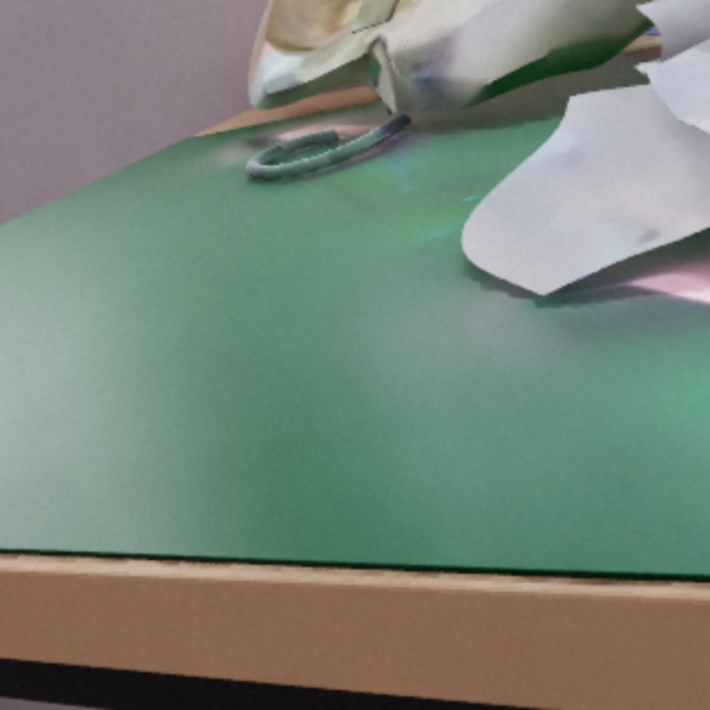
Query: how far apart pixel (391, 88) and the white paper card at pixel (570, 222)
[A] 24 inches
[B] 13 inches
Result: B
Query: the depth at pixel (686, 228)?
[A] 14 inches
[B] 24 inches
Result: A
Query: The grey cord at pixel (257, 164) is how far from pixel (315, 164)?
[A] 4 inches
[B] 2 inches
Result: B
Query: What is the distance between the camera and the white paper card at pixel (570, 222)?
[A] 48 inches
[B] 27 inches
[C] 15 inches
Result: C
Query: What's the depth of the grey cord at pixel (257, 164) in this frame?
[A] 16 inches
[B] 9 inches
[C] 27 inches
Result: C
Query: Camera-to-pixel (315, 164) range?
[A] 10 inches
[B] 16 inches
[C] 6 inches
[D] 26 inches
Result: D
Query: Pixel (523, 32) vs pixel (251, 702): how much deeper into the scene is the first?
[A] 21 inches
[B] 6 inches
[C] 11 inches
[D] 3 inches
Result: C
